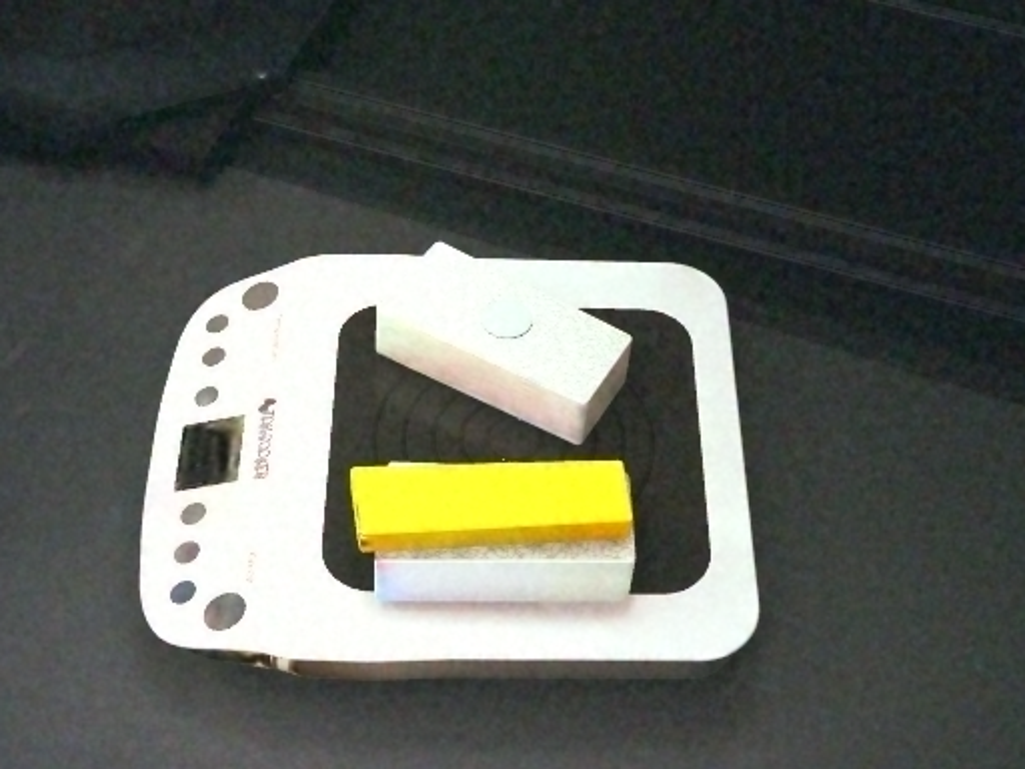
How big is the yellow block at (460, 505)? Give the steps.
True size: about 7.6 cm
Edges: (354, 509), (630, 499)
Apparent size = sqrt((630 - 354)^2 + (509 - 499)^2) = 276 px
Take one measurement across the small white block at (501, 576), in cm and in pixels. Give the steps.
True size: about 7.2 cm
Edges: (374, 587), (634, 565)
Apparent size = sqrt((634 - 374)^2 + (587 - 565)^2) = 261 px
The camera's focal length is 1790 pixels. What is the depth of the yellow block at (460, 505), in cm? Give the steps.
Depth = focal length * true size / apparent size = 1790 * 7.6 / 276 = 49.3 cm
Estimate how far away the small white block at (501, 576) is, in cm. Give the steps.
Depth = focal length * true size / apparent size = 1790 * 7.2 / 261 = 49.4 cm
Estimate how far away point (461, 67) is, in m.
0.718
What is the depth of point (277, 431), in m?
0.544
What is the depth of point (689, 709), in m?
0.526
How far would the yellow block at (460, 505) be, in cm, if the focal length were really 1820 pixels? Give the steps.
Depth = focal length * true size / apparent size = 1820 * 7.6 / 276 = 50.1 cm
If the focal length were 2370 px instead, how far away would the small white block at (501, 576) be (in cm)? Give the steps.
Depth = focal length * true size / apparent size = 2370 * 7.2 / 261 = 65.4 cm
